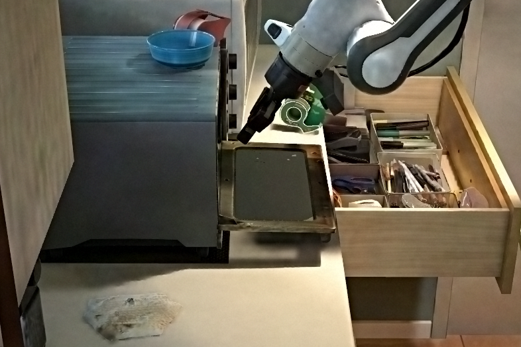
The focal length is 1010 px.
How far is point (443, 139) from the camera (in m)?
2.616
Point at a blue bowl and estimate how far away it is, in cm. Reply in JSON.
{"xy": [196, 46], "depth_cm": 178.4}
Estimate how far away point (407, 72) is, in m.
1.626
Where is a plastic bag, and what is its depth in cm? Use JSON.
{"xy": [113, 322], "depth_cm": 148.0}
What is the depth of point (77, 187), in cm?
157.9
